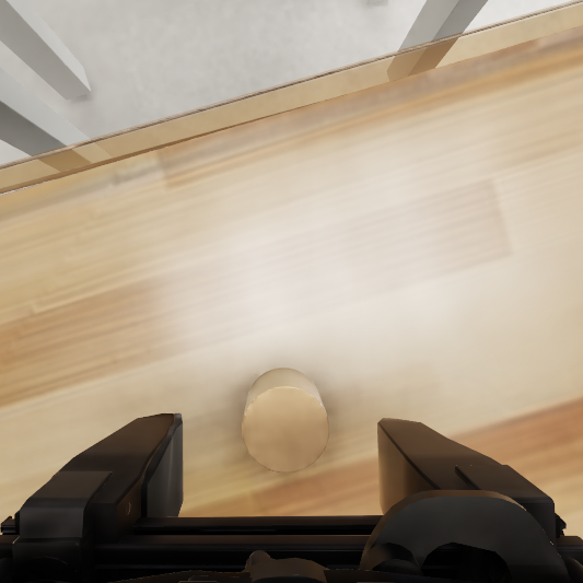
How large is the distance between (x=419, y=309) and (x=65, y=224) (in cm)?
13.7

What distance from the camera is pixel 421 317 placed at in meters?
0.176

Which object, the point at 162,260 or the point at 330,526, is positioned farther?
the point at 162,260

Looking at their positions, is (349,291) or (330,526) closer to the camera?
(330,526)

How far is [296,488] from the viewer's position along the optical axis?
0.580ft

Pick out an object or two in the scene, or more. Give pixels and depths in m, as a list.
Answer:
- beige cylinder [271,418]: 0.145 m

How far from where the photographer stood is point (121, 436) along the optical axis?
101 millimetres

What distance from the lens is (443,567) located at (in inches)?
2.97

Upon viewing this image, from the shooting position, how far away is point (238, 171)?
0.171 meters

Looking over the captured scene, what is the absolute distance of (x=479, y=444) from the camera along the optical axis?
179 mm

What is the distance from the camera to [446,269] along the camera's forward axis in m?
0.176

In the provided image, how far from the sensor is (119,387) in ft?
0.566

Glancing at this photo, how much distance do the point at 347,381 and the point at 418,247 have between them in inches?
2.24

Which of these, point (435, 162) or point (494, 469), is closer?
point (494, 469)

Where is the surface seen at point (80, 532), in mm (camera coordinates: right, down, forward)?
(-33, 37, 69)

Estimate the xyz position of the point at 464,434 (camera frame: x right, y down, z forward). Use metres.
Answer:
(0.066, 0.055, 0.179)

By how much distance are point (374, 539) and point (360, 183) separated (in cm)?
13.2
